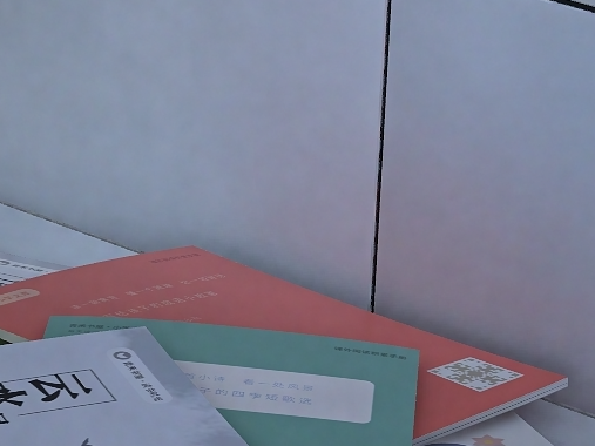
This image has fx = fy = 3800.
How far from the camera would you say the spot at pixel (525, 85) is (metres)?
about 1.64 m
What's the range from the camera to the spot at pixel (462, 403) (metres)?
about 1.60 m
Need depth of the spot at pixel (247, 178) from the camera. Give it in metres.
about 1.78 m
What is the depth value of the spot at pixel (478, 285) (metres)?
about 1.69 m
